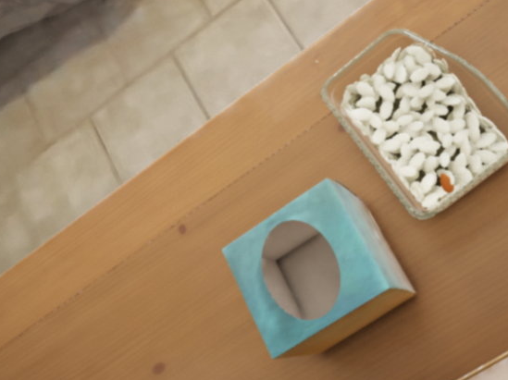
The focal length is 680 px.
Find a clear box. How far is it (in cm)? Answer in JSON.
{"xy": [367, 60], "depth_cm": 66.4}
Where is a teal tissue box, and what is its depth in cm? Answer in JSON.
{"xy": [310, 285], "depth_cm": 70.3}
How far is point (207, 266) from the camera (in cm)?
75.5
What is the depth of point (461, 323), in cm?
64.2
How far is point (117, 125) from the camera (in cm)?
193.9
